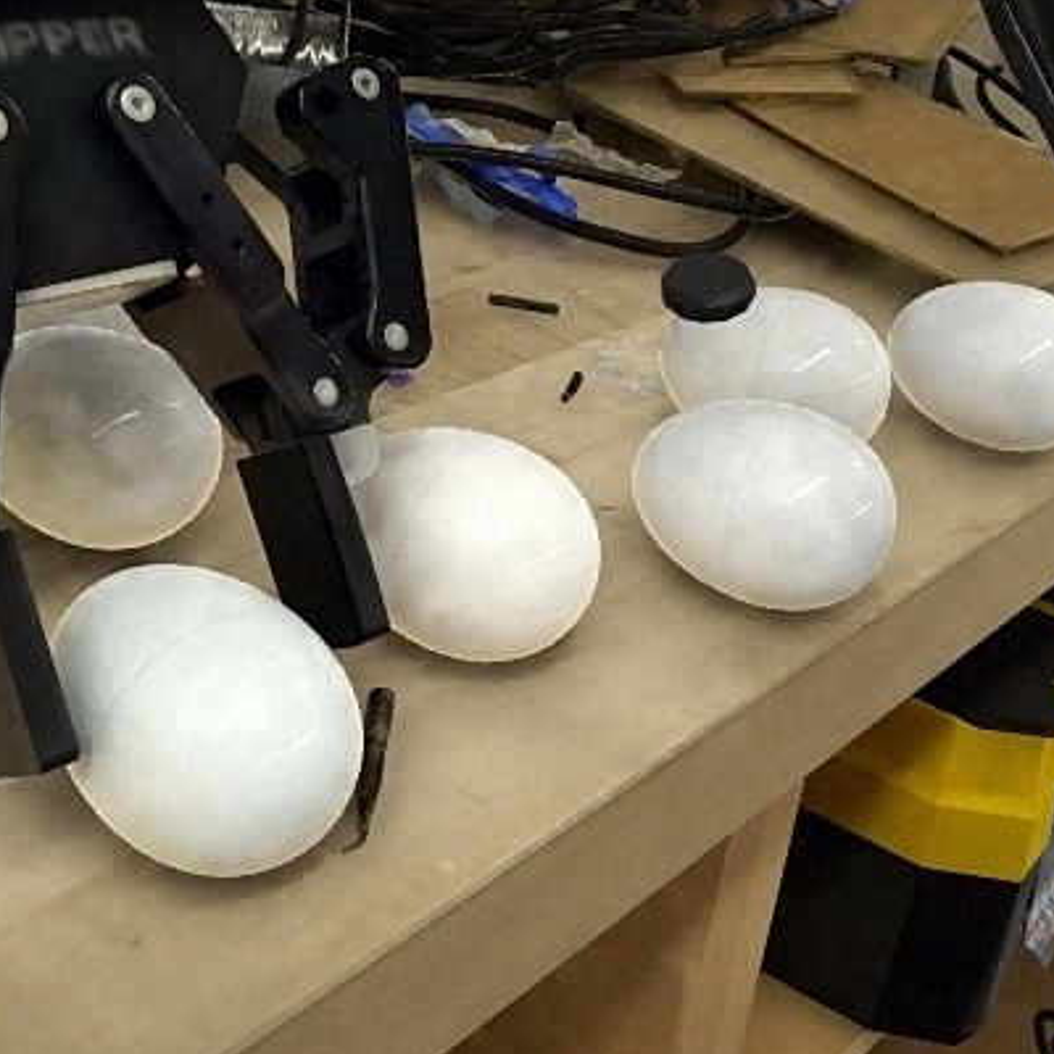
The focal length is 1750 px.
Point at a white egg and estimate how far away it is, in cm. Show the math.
Pixel: (797, 504)
Opposite edges: (635, 458), (890, 543)
Span in pixels = √((890 - 635)² + (543 - 458)²) = 269 px
Physical span ≈ 6.0 cm
Distance from the camera = focal length · physical span / span in pixels = 1750 · 6.0 / 269 = 39.0 cm
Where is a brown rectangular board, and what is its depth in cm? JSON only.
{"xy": [1005, 214], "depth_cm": 57.0}
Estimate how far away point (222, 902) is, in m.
0.29
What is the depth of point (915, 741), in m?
0.65
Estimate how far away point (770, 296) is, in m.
0.45
